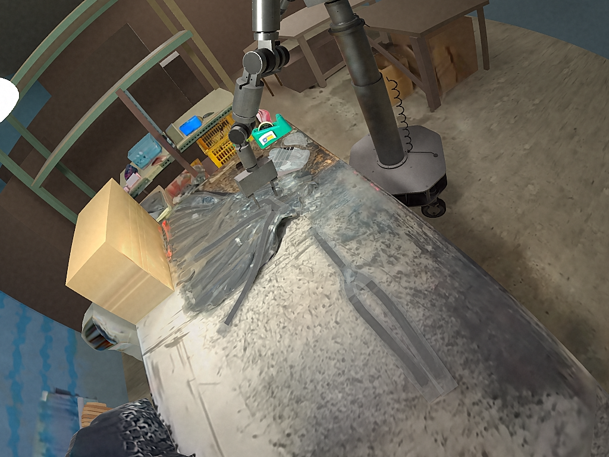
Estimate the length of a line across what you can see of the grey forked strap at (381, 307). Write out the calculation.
Real size ~ 12.3 cm
Edge pixels: (362, 324), (394, 297)
Apparent size = sqrt((394 - 362)**2 + (324 - 297)**2) = 42 px
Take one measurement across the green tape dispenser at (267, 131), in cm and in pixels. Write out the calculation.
Real size ~ 18.9 cm
Edge pixels: (255, 140), (285, 120)
Apparent size = sqrt((285 - 255)**2 + (140 - 120)**2) = 36 px
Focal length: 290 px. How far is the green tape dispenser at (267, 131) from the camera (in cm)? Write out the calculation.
Distance from the camera = focal length * real size / apparent size = 290 * 18.9 / 36 = 152.2 cm
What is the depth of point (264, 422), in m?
0.754
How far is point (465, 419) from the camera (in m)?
0.545
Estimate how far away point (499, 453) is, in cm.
45.2
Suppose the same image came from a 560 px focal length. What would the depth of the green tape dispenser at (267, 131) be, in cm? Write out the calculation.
Distance from the camera = focal length * real size / apparent size = 560 * 18.9 / 36 = 294.0 cm
